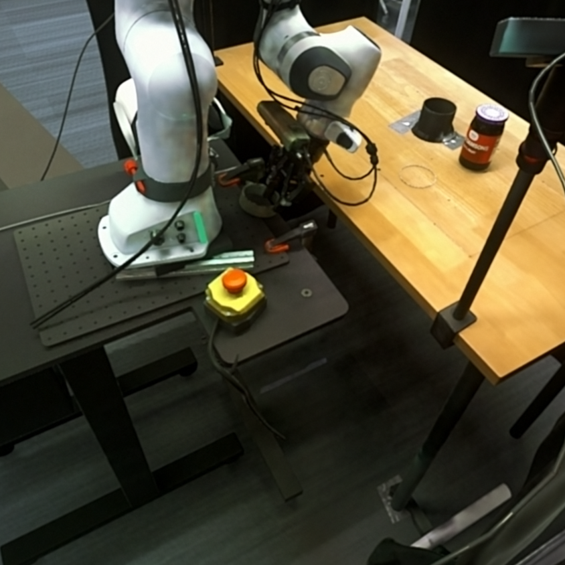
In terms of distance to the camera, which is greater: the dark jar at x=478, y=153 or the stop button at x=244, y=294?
The dark jar is the more distant one.

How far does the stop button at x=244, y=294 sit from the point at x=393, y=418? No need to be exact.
approx 41 in

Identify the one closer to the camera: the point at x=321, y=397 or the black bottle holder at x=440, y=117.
Closer: the black bottle holder at x=440, y=117

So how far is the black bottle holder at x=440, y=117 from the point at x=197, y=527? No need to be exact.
Around 49 in.

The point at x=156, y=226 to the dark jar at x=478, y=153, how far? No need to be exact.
About 28 in.

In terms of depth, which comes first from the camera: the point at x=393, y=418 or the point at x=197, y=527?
The point at x=197, y=527 is closer to the camera.

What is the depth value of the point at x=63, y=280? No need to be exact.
Roughly 37 in from the viewpoint.

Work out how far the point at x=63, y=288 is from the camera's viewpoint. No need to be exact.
Close to 37 in.

